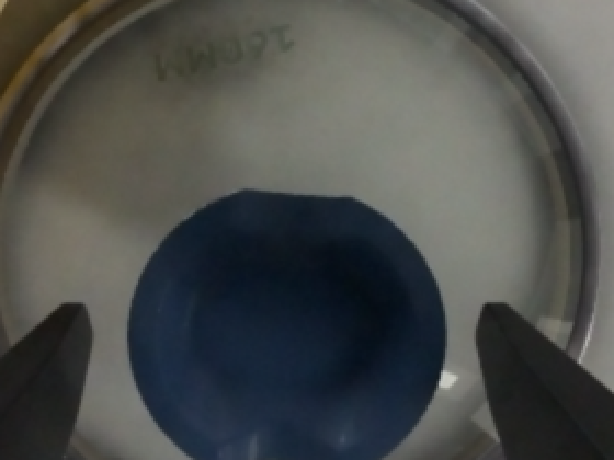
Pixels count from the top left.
What is the true 3D distance from the spot at column 277, row 439 to the spot at column 207, row 305, in centimeters?
I'd say 3.1 cm.
Is the spot at column 36, row 391 more remote from the camera than the spot at column 277, row 439? (yes/no)
No.
Please tell me the depth of the spot at column 207, row 305 as seen from the camera. Give it in centimeters.
11.5 cm, roughly.
What's the depth of the spot at column 325, row 334 in this frame, in centimeters?
Looks like 11.8 cm.
